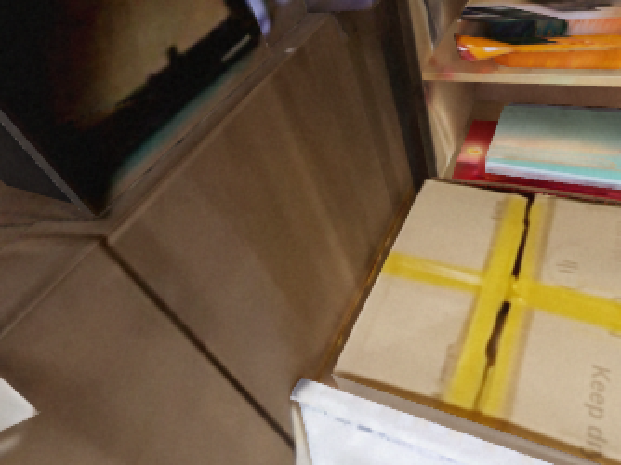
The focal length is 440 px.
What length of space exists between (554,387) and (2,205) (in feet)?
1.957

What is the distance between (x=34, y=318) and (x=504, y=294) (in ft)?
1.758

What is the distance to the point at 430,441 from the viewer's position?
525mm

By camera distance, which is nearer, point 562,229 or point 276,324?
point 276,324

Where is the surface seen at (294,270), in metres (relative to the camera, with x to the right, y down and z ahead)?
(-0.014, 0.039, 0.563)

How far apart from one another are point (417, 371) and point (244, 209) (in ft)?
1.028

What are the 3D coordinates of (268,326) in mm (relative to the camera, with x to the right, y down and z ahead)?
(-42, 99, 542)

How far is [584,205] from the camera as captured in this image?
657 millimetres

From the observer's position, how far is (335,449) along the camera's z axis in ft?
2.096

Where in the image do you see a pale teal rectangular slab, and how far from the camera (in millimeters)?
(605, 147), 714 millimeters

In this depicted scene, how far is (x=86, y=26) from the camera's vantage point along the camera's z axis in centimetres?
31.0

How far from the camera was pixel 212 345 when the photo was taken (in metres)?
0.470

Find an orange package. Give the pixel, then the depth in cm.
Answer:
[553, 53], 55.4 cm

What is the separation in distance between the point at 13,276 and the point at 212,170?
160 millimetres

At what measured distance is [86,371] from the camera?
0.363 meters

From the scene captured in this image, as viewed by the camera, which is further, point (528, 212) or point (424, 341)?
point (528, 212)

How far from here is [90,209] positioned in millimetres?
354

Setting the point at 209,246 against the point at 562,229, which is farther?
the point at 562,229

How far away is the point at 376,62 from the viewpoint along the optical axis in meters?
0.629
